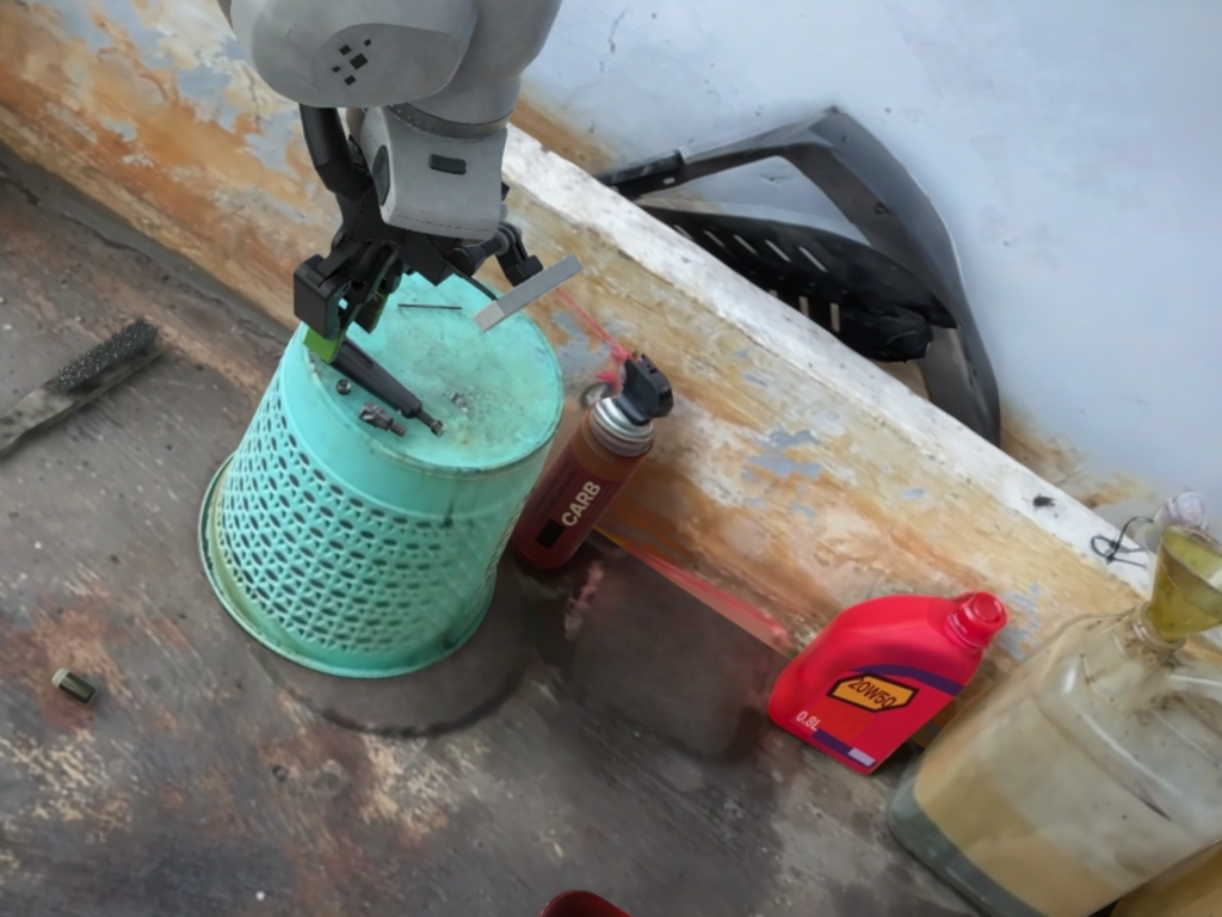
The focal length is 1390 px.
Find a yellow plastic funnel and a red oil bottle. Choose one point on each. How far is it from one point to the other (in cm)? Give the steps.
Yellow plastic funnel: pixel (1180, 561), depth ≈ 99.6 cm
Red oil bottle: pixel (847, 669), depth ≈ 116.7 cm
Gap across the image ≈ 23.3 cm
Depth gap = 116.7 - 99.6 = 17.1 cm
Total distance = √(gap across the image² + depth gap²) = √(23.3² + 17.1²) = 28.9 cm
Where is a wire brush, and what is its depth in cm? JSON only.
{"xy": [25, 422], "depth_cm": 110.4}
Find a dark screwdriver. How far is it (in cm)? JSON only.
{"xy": [364, 370], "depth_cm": 93.8}
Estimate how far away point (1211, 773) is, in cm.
104.7
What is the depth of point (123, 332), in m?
1.17
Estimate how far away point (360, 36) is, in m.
0.66
